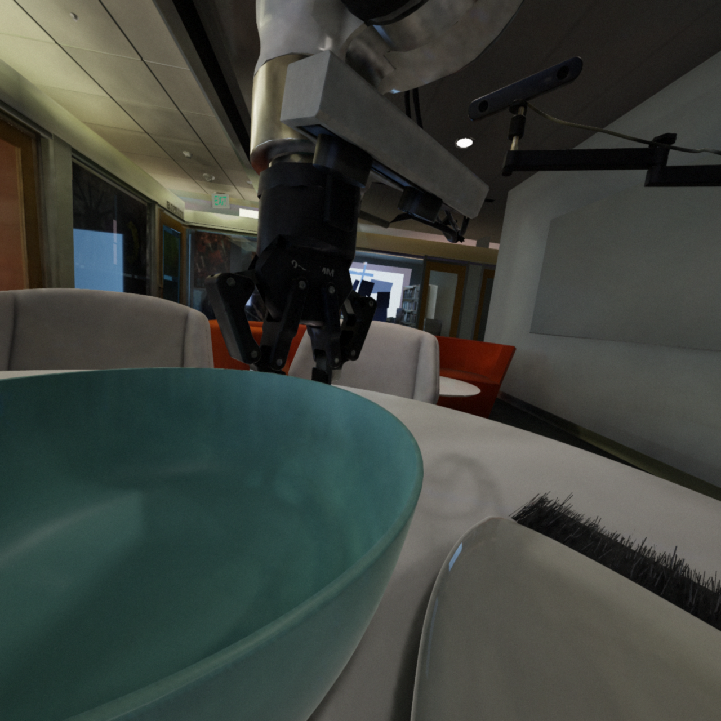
Identify the one closer to the camera: the spot at x=266, y=222 or the white dustpan brush at x=498, y=614.
white dustpan brush at x=498, y=614
Identify the one closer to the camera: the spot at x=173, y=454 or the spot at x=547, y=483.
spot at x=173, y=454
Identify the one closer to the camera: the spot at x=658, y=621 or the spot at x=320, y=253.
spot at x=658, y=621
Identify the one closer to the camera: the spot at x=677, y=638 or the spot at x=566, y=453.
spot at x=677, y=638
I'm wondering how far the spot at x=677, y=638 is from the white dustpan brush at x=498, y=614. In cm, please.
4.9
how far away is the spot at x=547, y=483 from the spot at x=173, y=454
In cm, please.
25.6
